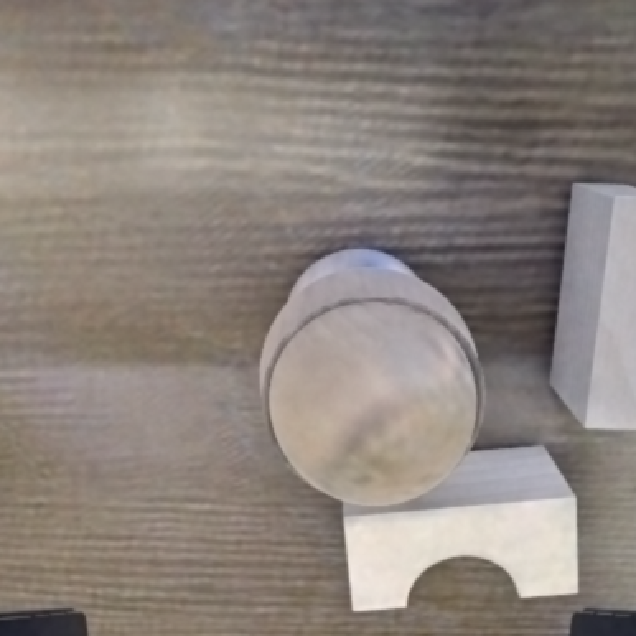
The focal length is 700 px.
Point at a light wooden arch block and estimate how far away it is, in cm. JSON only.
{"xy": [490, 500], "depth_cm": 18.5}
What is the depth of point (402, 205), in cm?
19.6
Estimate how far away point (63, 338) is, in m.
0.206
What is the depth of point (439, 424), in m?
0.129
